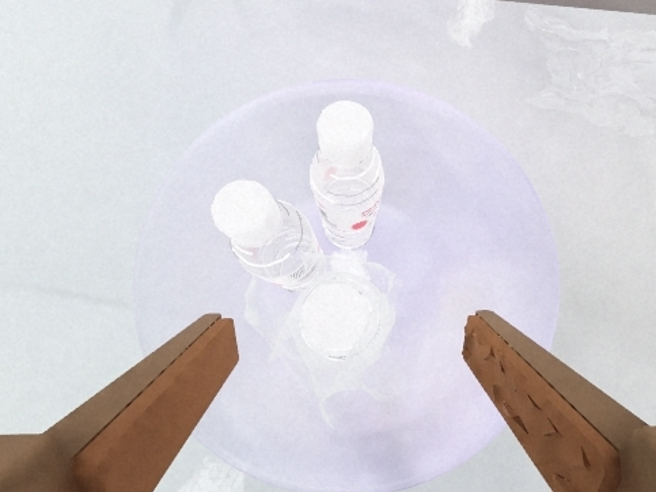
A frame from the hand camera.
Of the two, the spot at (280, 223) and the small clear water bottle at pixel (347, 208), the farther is the small clear water bottle at pixel (347, 208).
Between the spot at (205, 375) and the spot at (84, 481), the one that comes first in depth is the spot at (84, 481).
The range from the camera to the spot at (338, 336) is 4.7 inches.
